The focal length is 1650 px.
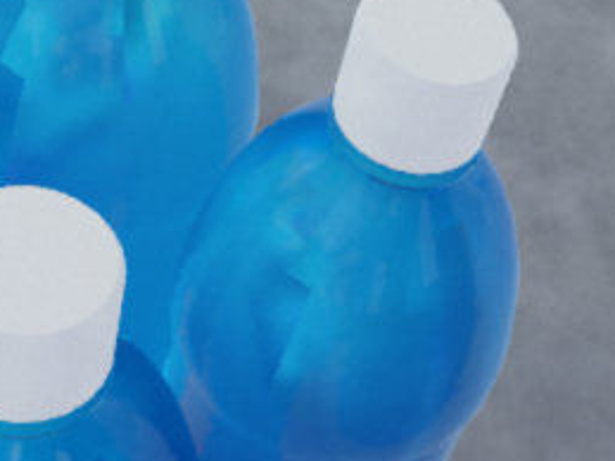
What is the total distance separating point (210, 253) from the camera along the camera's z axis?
34.8 centimetres

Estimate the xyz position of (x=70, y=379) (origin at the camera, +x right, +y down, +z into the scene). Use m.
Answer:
(-0.037, 0.023, 0.262)

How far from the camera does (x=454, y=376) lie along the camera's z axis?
346mm

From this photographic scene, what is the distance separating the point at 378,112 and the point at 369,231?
2.8 centimetres

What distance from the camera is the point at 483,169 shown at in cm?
33.9

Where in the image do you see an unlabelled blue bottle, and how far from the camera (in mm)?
[409,310], 330 mm

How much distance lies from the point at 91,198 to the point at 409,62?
0.336 ft

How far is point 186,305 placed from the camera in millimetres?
359

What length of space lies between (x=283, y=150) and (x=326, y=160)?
0.013 m

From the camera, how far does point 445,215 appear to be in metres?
0.327

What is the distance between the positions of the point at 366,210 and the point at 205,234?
44 mm

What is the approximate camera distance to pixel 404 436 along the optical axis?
35.2 cm

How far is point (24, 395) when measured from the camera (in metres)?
0.262

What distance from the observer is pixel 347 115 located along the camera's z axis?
31.4 centimetres

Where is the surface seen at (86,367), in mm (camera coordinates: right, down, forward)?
(-35, 22, 263)
